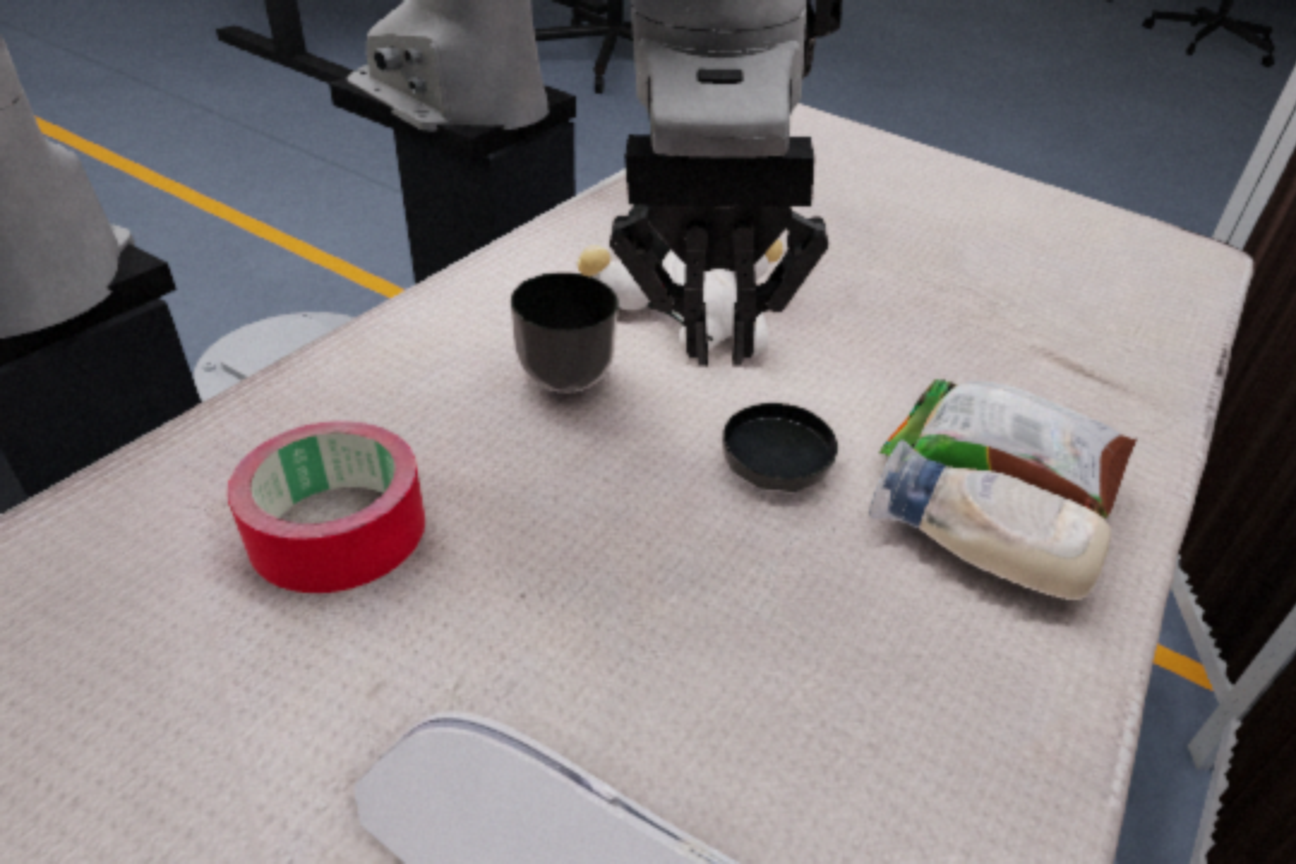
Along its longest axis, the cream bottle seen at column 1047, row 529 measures 0.111 metres.
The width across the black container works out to 0.082 metres.
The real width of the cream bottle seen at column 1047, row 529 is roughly 0.062 metres.
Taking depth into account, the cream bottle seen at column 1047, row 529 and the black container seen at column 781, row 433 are 0.203 metres apart.
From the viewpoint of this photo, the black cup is 0.641 metres away.
